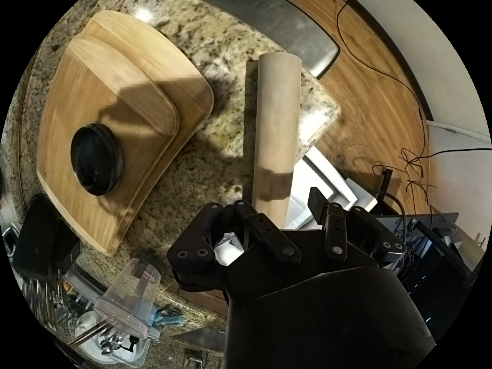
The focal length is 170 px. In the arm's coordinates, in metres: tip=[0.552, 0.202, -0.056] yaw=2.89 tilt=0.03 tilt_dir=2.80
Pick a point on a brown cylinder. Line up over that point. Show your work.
Brown cylinder: at (284, 93)
Where the gripper would land: (278, 188)
Error right in the picture ≈ -0.003 m
Error up in the picture ≈ 0.097 m
Picture right, in the arm's axes = (cos(yaw), sin(yaw)) = (cos(2.89), sin(2.89)) = (-0.969, 0.249)
Picture up, in the arm's axes = (-sin(yaw), cos(yaw)) = (-0.249, -0.969)
Move = error right * picture right + error up * picture up = -0.003 * (-0.969, 0.249) + 0.097 * (-0.249, -0.969) = (-0.021, -0.095) m
Target = tip + move = (0.552, 0.202) + (-0.021, -0.095) = (0.531, 0.107) m
Distance to move = sqrt((-0.021)^2 + (-0.095)^2) = 0.097 m
Lined up before the move (within 0.02 m)? 0.097 >= 0.02, so no
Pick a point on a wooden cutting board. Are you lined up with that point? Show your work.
Wooden cutting board: at (123, 98)
Where the gripper would land: (278, 188)
Error right in the picture ≈ -0.184 m
Error up in the picture ≈ 0.102 m
Picture right, in the arm's axes = (cos(yaw), sin(yaw)) = (cos(2.89), sin(2.89)) = (-0.969, 0.249)
Picture up, in the arm's axes = (-sin(yaw), cos(yaw)) = (-0.249, -0.969)
Move = error right * picture right + error up * picture up = -0.184 * (-0.969, 0.249) + 0.102 * (-0.249, -0.969) = (0.153, -0.145) m
Target = tip + move = (0.552, 0.202) + (0.153, -0.145) = (0.705, 0.057) m
Distance to move = sqrt(0.153^2 + (-0.145)^2) = 0.211 m
Lined up (within 0.02 m)? 0.211 >= 0.02, so no
